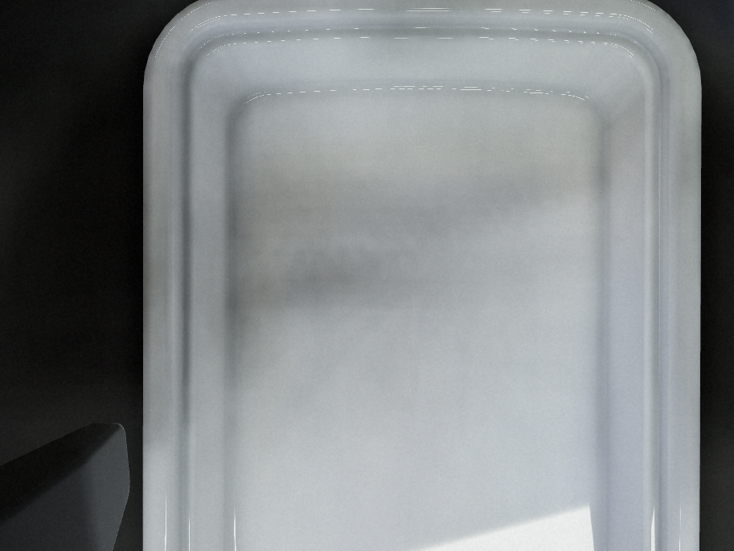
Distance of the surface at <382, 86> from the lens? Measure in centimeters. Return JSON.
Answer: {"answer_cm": 16.4}
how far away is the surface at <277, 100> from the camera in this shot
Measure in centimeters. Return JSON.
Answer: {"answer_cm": 16.5}
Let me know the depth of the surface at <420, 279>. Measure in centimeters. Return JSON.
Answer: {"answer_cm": 16.5}
